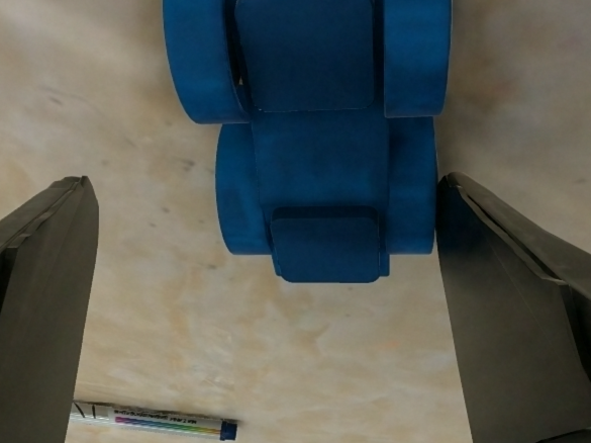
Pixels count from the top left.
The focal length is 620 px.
The segment joining point <61, 414> and the white marker at <218, 429> has a length of 209mm.
Between point <574, 117> and the white marker at <218, 429>, the more distant from the lens is the white marker at <218, 429>.
Straight-line distance, point <401, 381> to point <324, 9>: 204mm.
